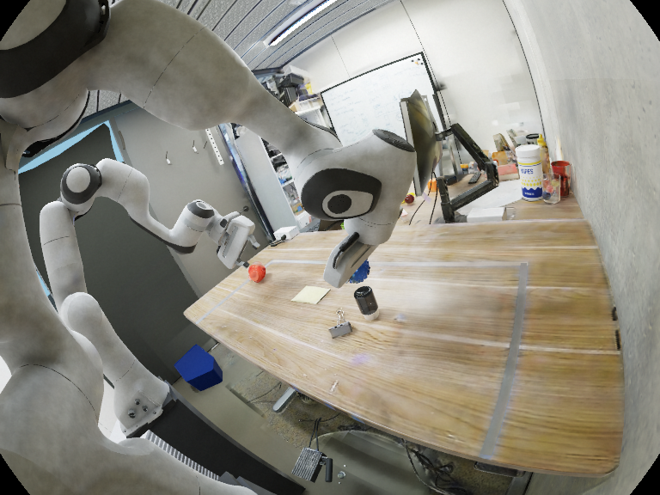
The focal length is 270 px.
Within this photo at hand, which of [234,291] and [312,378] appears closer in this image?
[312,378]

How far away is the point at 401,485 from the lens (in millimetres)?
811

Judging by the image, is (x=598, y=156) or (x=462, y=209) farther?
(x=462, y=209)

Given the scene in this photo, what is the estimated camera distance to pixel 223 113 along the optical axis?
9.61 inches

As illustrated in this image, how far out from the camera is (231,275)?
129.3 centimetres

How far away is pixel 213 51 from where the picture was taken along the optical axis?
18.6cm

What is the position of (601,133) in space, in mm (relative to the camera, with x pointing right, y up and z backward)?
(608, 255, -336)

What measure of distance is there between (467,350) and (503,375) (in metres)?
0.10

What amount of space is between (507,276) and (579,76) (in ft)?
1.91

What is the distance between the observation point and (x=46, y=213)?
1.281 feet

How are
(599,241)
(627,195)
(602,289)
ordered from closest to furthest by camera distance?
(627,195) < (602,289) < (599,241)

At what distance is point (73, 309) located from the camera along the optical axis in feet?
1.26

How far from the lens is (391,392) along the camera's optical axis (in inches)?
16.97

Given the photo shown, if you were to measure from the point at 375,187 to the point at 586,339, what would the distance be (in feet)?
1.56

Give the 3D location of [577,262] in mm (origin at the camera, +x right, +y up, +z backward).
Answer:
(607, -37, -460)

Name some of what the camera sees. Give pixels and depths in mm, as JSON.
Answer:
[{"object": "white wipes canister", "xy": [528, 166], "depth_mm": 818}, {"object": "black bottle", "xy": [365, 302], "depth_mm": 606}, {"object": "clear cup", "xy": [553, 182], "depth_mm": 747}]

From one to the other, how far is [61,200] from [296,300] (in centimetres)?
77.2

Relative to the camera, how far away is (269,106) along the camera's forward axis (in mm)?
333
